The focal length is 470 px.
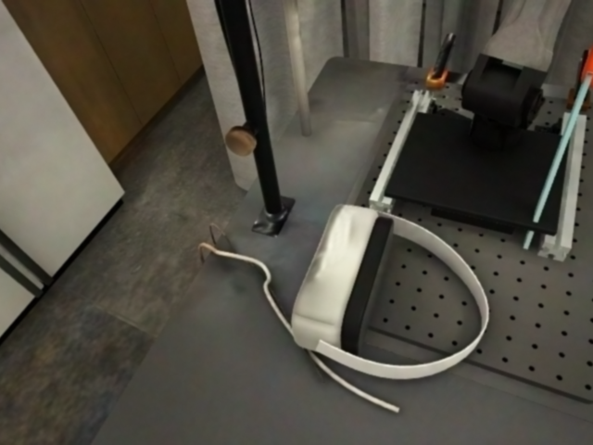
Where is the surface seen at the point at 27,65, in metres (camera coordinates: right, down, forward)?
(-0.855, -0.499, 1.454)

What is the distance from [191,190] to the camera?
6.899ft

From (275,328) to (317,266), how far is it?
0.11 meters

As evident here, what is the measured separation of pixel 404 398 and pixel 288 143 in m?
0.42

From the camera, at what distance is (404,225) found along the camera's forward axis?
571 mm

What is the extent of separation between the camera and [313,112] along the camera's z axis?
793 mm

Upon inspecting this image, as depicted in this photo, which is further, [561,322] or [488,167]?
[488,167]

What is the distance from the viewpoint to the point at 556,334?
1.658 feet

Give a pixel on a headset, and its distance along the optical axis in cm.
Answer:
(343, 316), 46.8 cm

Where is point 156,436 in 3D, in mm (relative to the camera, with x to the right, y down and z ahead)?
(-151, 229, 496)

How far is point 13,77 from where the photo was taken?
56.11 inches

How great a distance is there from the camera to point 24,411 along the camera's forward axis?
5.139 ft

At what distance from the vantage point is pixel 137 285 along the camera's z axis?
5.987 feet

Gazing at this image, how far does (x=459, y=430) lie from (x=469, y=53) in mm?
1185

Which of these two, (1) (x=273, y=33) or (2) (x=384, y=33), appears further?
(1) (x=273, y=33)

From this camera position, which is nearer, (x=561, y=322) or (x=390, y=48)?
(x=561, y=322)

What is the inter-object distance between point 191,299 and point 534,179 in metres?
0.46

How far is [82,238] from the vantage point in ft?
6.14
